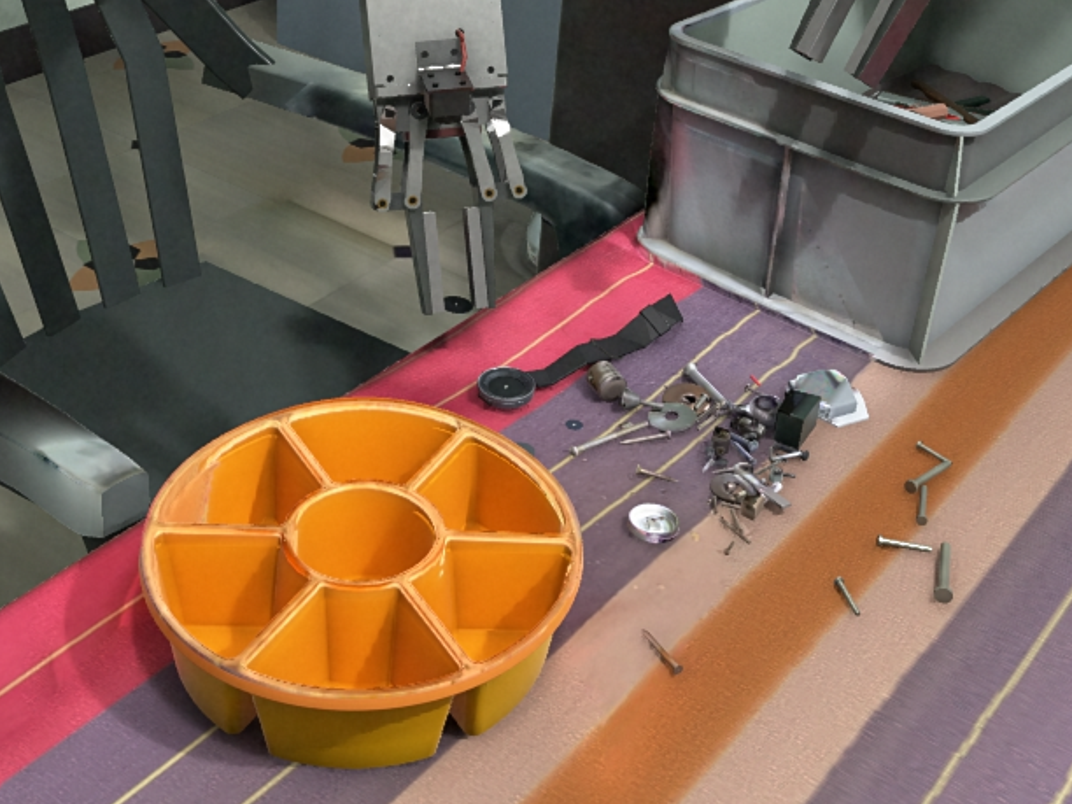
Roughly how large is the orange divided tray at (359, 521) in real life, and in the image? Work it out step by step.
Actual span ≈ 20.8 cm
Edges: (175, 662), (563, 489)
Apparent span = √((563 − 175)² + (662 − 489)²) = 425 px
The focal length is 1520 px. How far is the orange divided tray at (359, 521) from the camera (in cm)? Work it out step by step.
Distance = focal length × actual span ÷ apparent span = 1520 × 20.8 ÷ 425 = 74.4 cm
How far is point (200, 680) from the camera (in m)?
0.670
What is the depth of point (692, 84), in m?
1.016
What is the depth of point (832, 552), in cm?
81.1
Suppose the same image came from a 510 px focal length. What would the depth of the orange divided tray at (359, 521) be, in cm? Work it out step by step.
Distance = focal length × actual span ÷ apparent span = 510 × 20.8 ÷ 425 = 25.0 cm
